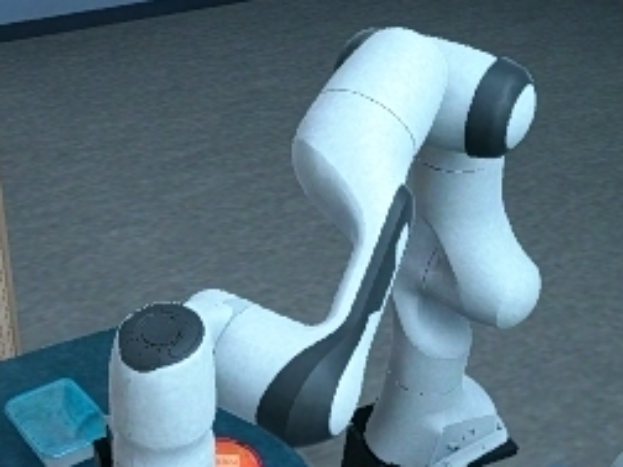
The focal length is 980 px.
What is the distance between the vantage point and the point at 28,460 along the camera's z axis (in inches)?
55.81

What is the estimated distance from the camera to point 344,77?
94.4cm

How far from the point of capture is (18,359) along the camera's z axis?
5.271 feet

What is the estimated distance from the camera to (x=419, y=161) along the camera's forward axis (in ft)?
3.947

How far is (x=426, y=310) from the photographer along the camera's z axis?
4.520ft

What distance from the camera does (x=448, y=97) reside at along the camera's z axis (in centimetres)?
102.4

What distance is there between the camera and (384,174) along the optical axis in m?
0.893

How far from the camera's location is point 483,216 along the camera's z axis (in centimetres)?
123.0

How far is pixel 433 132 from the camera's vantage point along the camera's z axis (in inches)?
41.20
